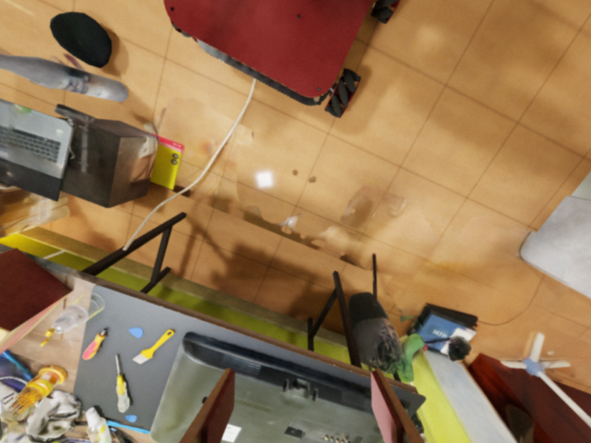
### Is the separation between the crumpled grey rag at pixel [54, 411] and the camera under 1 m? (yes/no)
Yes.

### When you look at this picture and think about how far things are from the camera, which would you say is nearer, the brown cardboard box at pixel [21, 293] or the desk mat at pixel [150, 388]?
The closer one is the brown cardboard box.

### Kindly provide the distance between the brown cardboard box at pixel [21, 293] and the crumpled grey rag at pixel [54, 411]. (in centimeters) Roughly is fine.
Roughly 37 cm.

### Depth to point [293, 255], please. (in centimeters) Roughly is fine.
Looks like 124 cm.

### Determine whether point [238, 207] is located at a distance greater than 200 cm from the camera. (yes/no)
No.

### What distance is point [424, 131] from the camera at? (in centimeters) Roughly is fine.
Somewhere near 96 cm.

